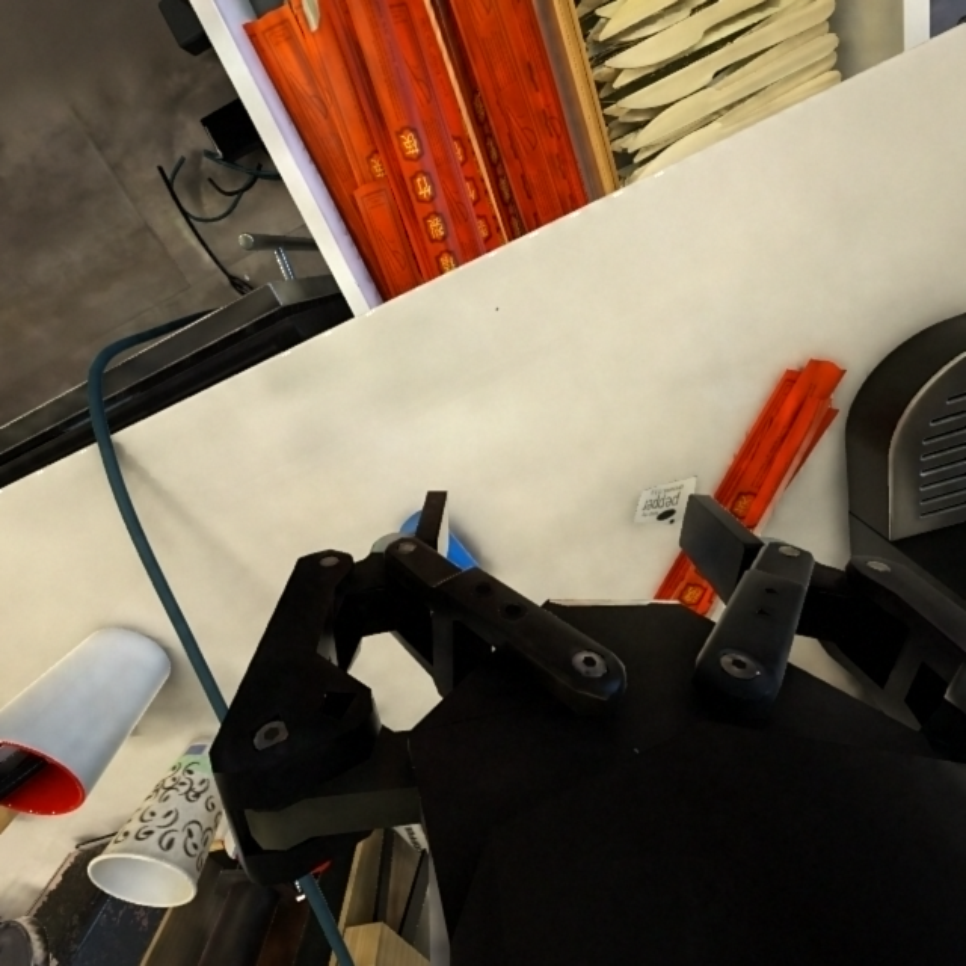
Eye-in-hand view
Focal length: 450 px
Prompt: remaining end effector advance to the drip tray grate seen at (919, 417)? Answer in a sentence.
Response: The along-axis distance from the fingertips to the drip tray grate seen at (919, 417) works out to 8.2 centimetres.

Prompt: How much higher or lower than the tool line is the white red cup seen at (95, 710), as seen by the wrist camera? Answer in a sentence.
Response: In the gripper's frame, the white red cup seen at (95, 710) sits relative to its pointing line, up or down, at 21.6 centimetres down.

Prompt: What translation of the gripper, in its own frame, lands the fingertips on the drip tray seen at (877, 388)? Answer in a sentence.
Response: The displacement from the fingertips to the drip tray seen at (877, 388) in the end-effector frame is 20.9 centimetres right, 2.4 centimetres up and 10.9 centimetres forward.

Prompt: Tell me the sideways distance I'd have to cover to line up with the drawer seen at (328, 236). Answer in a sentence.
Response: The left/right gap between the gripper fingers and the drawer seen at (328, 236) measures 13.4 centimetres left.

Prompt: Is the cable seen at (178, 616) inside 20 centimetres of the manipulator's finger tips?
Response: No.

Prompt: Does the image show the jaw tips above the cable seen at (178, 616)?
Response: Yes.

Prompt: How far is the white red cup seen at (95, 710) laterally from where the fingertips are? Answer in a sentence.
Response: The TCP must translate sideways to align with the white red cup seen at (95, 710), by 32.3 centimetres left.

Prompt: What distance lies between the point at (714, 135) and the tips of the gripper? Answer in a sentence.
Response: The Euclidean distance from the gripper fingertips to the point at (714, 135) is 30.0 centimetres.

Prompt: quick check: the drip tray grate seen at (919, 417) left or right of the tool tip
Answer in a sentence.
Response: With the gripper as reference, the drip tray grate seen at (919, 417) sits to the right.

